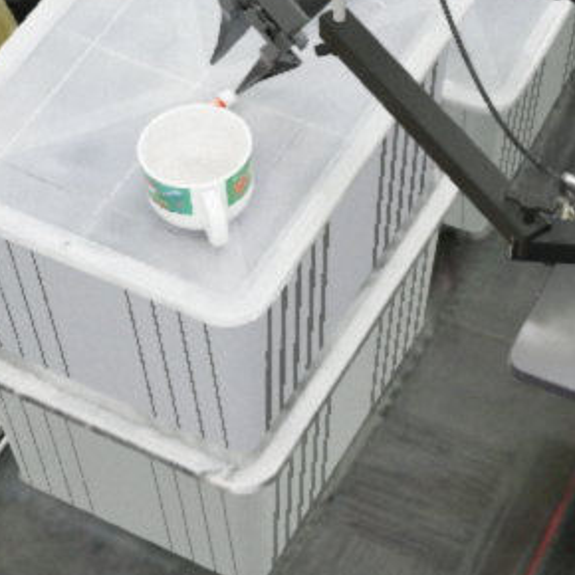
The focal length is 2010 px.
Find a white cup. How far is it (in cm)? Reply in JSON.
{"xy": [183, 155], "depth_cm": 215.9}
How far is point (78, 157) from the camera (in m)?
2.20
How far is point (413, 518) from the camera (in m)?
2.61
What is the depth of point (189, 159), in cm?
216.2
